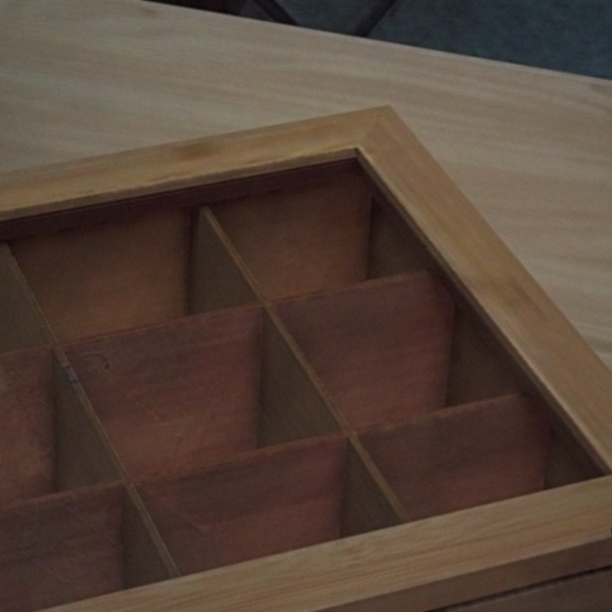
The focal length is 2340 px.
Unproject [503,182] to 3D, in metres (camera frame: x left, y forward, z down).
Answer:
(-0.079, 0.944, -0.050)

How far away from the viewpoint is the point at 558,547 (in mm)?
633

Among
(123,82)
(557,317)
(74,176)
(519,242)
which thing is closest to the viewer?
(557,317)

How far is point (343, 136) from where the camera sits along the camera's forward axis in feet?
2.627

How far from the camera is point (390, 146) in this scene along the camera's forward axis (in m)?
0.797

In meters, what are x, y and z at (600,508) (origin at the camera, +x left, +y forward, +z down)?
(-0.081, 0.647, 0.056)

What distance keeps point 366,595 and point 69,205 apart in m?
0.206

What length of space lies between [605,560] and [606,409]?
5.7 cm

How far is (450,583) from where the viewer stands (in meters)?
0.624

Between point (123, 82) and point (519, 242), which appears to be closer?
point (519, 242)

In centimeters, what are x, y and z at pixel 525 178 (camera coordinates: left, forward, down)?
(-8.9, 94.7, -5.2)

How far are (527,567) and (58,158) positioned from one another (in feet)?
1.225

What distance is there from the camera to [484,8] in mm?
2314

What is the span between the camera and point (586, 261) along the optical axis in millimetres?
901

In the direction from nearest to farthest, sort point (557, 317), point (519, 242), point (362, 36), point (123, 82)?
point (557, 317) < point (519, 242) < point (123, 82) < point (362, 36)

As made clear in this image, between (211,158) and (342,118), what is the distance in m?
0.053

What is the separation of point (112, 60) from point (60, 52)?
0.024 metres

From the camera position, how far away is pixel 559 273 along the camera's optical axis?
0.893m

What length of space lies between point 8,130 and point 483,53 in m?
1.326

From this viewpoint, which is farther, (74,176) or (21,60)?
(21,60)

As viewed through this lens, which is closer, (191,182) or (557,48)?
(191,182)

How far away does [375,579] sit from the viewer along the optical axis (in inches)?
24.39

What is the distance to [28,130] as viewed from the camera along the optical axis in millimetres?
960
